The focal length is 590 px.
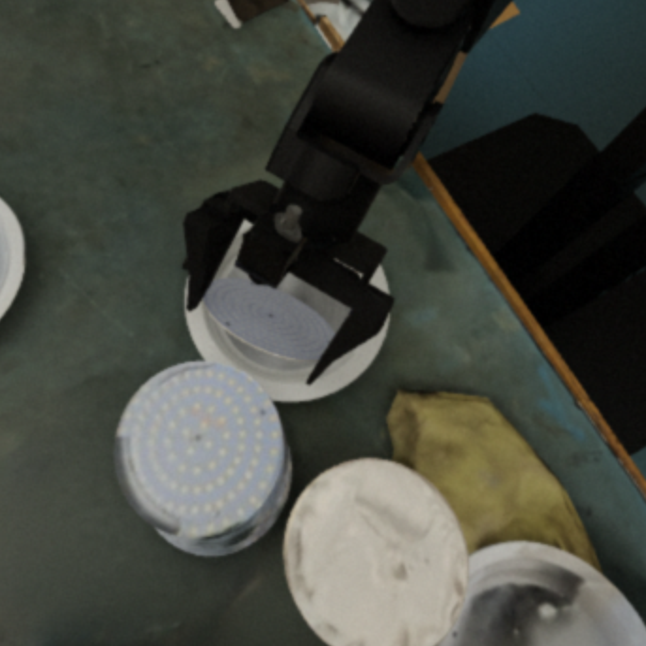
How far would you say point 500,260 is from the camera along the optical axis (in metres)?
1.061

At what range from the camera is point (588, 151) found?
3.923 ft

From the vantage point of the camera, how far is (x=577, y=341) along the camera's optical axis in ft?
3.528

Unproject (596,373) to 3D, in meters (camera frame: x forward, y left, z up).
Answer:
(1.063, -0.450, -0.076)

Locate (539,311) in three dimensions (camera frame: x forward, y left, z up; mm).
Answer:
(1032, -354, 26)

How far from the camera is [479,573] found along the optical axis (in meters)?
0.452

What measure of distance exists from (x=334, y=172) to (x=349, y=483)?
193mm

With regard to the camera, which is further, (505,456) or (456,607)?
(505,456)

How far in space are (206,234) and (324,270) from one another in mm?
79

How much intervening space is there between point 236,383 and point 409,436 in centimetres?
15.7

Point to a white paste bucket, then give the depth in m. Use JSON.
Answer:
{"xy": [385, 564], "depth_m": 0.374}

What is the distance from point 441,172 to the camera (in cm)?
114.2

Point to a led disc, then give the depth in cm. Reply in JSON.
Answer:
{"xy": [193, 422], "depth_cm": 39.9}

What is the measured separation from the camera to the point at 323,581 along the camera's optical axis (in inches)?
14.62

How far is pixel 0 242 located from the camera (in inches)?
19.31

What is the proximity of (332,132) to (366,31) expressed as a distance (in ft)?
0.199

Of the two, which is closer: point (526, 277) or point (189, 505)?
point (189, 505)

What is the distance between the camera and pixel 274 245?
284mm

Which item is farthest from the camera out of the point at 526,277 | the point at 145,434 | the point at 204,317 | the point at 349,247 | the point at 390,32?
the point at 526,277
